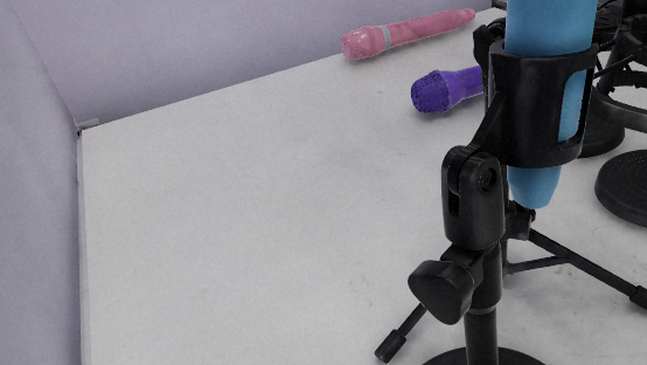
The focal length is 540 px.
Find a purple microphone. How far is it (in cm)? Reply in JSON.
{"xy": [445, 85], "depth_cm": 62.2}
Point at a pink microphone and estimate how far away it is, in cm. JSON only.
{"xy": [376, 38], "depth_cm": 80.6}
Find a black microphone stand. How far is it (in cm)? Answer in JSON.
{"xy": [635, 47], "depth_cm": 24.4}
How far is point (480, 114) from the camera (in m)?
0.640
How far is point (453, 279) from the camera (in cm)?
20.5
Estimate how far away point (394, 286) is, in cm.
42.8
